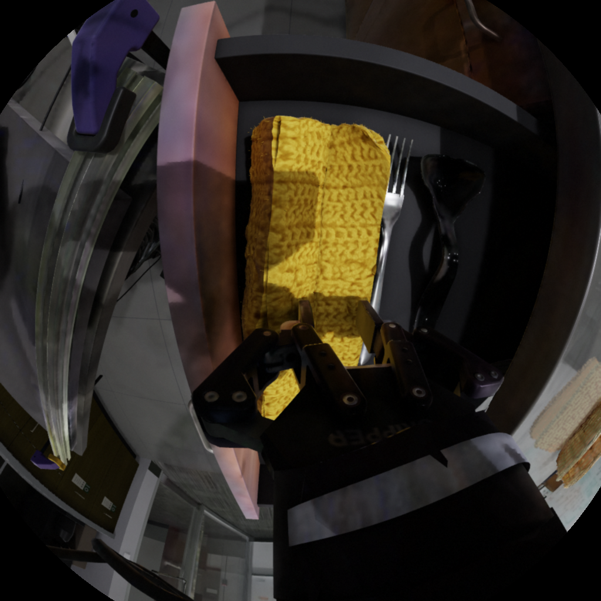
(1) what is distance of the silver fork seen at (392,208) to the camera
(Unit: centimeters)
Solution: 17.3cm
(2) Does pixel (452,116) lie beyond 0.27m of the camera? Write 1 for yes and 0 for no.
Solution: 0
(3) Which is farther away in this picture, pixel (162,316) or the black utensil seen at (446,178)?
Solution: pixel (162,316)
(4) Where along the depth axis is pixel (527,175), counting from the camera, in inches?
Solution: 6.2in
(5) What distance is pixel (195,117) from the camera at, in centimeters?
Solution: 7.7cm
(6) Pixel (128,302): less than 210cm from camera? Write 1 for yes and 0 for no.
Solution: 1
